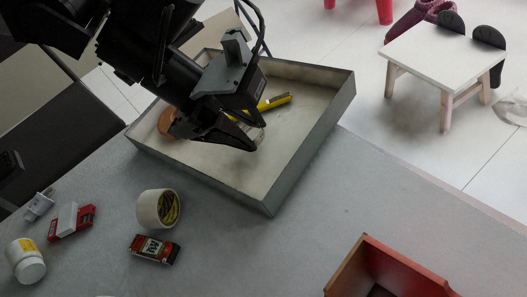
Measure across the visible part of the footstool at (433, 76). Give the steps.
True size ≈ 32.7 cm
Edge pixels: (388, 60), (490, 98)
Size in pixels = √((490 - 388)² + (98 - 60)²) = 109 px
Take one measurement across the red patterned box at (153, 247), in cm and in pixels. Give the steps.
True size ≈ 2.5 cm
Edge pixels: (150, 259), (156, 238)
Size in pixels = √((156 - 150)² + (259 - 238)²) = 22 px
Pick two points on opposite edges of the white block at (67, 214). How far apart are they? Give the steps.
True size ≈ 5.1 cm
Edge pixels: (65, 236), (69, 202)
Size in pixels = √((69 - 65)² + (236 - 202)²) = 34 px
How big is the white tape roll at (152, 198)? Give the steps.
True size ≈ 5.7 cm
Edge pixels: (135, 209), (180, 207)
Size in pixels = √((180 - 135)² + (209 - 207)²) = 45 px
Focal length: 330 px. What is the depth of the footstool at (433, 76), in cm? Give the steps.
Depth = focal length · true size / size in pixels = 330 · 32.7 / 109 = 99.0 cm
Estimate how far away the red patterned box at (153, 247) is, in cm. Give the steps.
Depth = focal length · true size / size in pixels = 330 · 2.5 / 22 = 37.5 cm
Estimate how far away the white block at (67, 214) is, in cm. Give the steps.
Depth = focal length · true size / size in pixels = 330 · 5.1 / 34 = 49.5 cm
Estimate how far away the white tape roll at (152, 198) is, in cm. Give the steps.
Depth = focal length · true size / size in pixels = 330 · 5.7 / 45 = 41.8 cm
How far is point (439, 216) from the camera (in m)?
0.322
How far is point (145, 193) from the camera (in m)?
0.412
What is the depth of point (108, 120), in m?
0.872
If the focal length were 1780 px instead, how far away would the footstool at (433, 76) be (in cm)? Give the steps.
Depth = focal length · true size / size in pixels = 1780 · 32.7 / 109 = 534.0 cm
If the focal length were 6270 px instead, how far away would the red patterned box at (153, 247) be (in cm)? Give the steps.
Depth = focal length · true size / size in pixels = 6270 · 2.5 / 22 = 712.5 cm
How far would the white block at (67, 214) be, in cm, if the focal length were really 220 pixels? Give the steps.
Depth = focal length · true size / size in pixels = 220 · 5.1 / 34 = 33.0 cm
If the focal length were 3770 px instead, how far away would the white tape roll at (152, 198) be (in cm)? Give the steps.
Depth = focal length · true size / size in pixels = 3770 · 5.7 / 45 = 477.5 cm
